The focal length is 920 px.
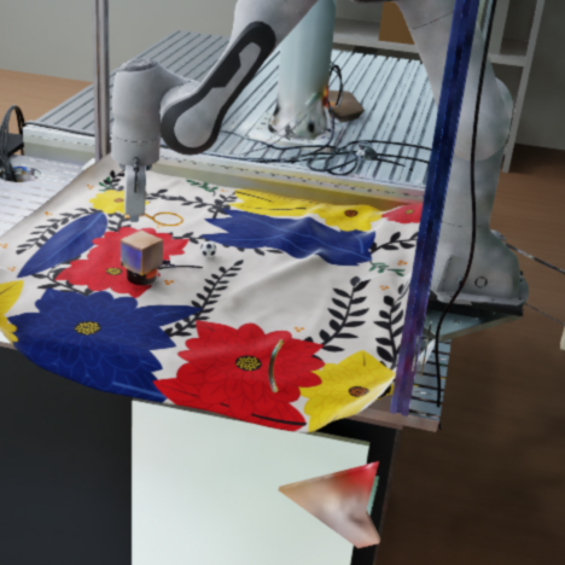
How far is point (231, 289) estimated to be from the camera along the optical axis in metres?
1.816

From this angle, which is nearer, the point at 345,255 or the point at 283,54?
the point at 345,255

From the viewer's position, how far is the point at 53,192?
2.175m

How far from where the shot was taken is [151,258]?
1.780 meters

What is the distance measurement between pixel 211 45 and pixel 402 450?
1.565m

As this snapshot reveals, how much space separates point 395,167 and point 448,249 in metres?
0.636

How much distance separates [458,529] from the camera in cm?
236.0

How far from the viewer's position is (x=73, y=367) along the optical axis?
157.1cm

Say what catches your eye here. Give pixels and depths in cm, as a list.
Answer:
- wooden cube (138, 248): 175.2 cm

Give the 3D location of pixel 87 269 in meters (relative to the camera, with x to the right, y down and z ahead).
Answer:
(-0.392, -0.026, 1.843)

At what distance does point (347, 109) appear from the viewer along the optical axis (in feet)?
8.455

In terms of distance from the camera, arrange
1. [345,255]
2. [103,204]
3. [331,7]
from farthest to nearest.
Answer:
[331,7], [103,204], [345,255]

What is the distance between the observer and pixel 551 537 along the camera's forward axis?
236.3cm

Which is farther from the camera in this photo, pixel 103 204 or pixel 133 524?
pixel 103 204

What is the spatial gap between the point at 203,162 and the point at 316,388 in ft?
2.949

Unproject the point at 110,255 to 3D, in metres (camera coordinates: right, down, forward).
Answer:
(-0.358, -0.057, 1.909)

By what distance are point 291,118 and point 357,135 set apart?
0.215 metres

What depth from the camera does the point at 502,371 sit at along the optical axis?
9.978ft
